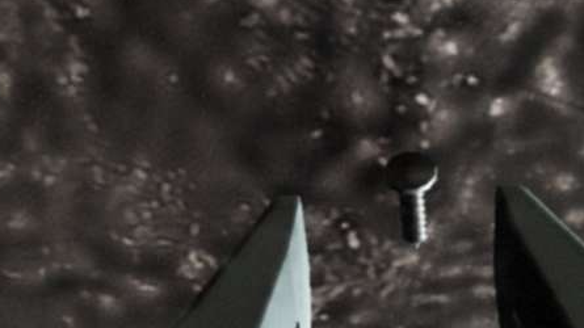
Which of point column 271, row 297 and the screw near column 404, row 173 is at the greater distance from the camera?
screw near column 404, row 173

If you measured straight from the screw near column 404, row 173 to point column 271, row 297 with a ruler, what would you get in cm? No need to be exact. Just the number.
4

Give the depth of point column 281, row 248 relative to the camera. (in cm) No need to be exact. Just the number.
10

